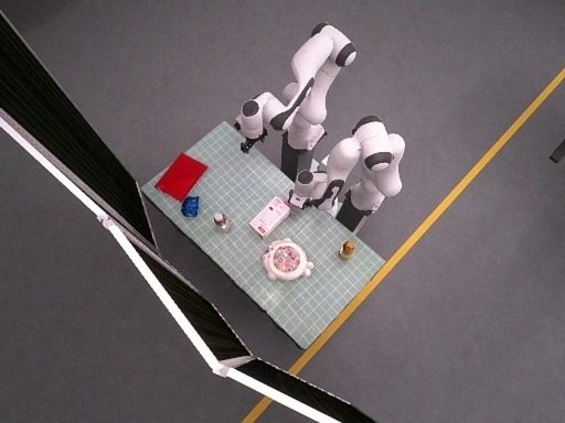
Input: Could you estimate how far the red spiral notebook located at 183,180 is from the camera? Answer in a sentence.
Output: Its depth is about 6.9 feet.
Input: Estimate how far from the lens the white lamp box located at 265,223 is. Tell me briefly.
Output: Roughly 6.4 feet.
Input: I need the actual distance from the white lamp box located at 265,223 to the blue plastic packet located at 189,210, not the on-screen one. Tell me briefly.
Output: 1.4 feet or so.
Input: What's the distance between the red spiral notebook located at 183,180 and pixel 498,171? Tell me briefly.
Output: Straight line: 7.7 feet.
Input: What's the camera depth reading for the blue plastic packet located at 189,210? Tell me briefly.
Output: About 6.7 feet.
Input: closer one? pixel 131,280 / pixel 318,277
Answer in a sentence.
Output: Pixel 318,277 is closer.
